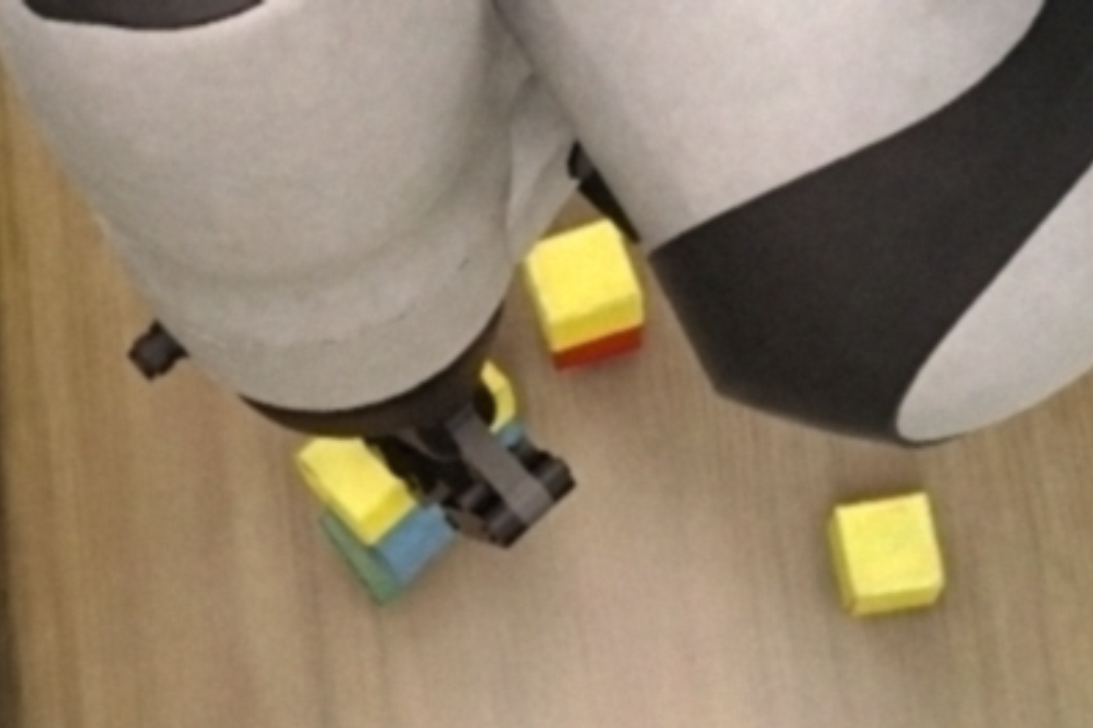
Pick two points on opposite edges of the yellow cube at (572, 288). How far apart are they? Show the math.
True size: about 3.3 cm
Edges: (534, 301), (633, 268)
Size in the image = sqrt((633 - 534)^2 + (301 - 268)^2) = 104 px
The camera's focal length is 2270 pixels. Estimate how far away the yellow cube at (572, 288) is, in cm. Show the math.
Distance = focal length * true size / size in the image = 2270 * 3.3 / 104 = 72.0 cm
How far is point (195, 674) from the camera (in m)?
0.758
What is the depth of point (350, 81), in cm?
36.1
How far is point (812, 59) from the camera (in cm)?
35.5
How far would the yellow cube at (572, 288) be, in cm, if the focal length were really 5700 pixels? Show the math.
Distance = focal length * true size / size in the image = 5700 * 3.3 / 104 = 180.9 cm
